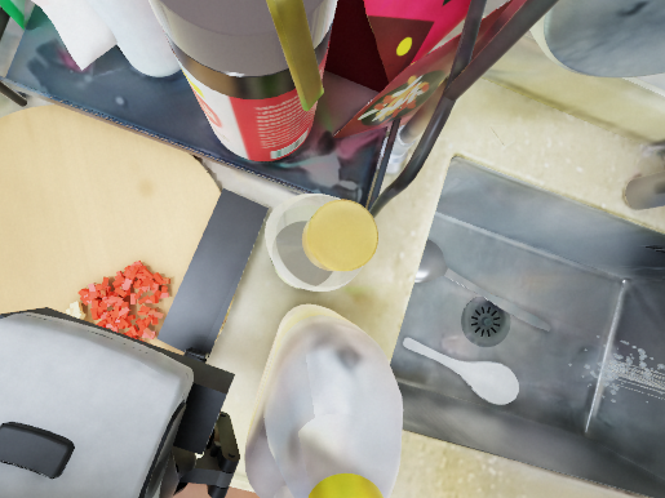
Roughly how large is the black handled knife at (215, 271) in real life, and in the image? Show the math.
Real size ~ 18.0 cm
Opposite edges: (181, 350), (248, 198)
Size in the image = sqrt((248 - 181)**2 + (350 - 198)**2) = 166 px
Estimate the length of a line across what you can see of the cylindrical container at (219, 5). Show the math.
Real size ~ 9.0 cm
Opposite edges: (151, 5), (335, 5)
Size in the image = 335 - 151 = 184 px
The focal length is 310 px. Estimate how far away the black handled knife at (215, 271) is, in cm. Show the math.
Distance from the camera = focal length * real size / size in the image = 310 * 18.0 / 166 = 33.6 cm
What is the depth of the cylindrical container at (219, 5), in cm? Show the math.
Distance from the camera = focal length * real size / size in the image = 310 * 9.0 / 184 = 15.2 cm
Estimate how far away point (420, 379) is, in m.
0.621
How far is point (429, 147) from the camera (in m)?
0.204
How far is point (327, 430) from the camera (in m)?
0.149
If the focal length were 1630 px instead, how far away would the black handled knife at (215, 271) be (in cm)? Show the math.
Distance from the camera = focal length * real size / size in the image = 1630 * 18.0 / 166 = 176.7 cm
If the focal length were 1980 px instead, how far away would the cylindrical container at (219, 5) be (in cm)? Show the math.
Distance from the camera = focal length * real size / size in the image = 1980 * 9.0 / 184 = 96.8 cm
